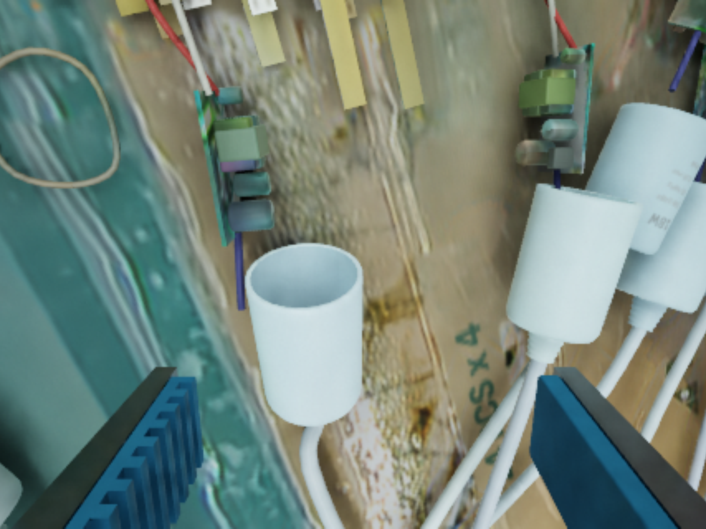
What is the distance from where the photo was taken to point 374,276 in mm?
155

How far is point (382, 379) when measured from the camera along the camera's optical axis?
166mm

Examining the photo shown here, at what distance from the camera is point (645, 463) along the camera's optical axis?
2.37 inches

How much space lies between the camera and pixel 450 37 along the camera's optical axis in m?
0.143

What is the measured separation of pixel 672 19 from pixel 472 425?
0.151 metres

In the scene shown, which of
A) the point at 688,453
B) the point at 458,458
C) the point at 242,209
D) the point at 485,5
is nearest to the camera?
the point at 242,209

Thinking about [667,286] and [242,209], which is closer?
[242,209]

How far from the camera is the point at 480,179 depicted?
0.158 m

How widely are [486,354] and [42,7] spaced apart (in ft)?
0.528

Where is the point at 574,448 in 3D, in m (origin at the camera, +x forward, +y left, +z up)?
(0.069, -0.030, -0.025)

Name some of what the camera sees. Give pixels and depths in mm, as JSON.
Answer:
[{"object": "white socket", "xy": [295, 291], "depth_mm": 138}]

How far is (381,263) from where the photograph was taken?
6.09 inches

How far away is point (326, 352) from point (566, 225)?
0.072m

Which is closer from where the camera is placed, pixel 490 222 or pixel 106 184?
pixel 106 184

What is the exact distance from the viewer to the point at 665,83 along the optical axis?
17.3 centimetres

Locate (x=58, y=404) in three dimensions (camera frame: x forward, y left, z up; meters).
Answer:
(0.133, 0.078, -0.037)

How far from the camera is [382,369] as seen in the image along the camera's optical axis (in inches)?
6.51

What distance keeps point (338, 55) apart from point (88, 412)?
0.380 feet
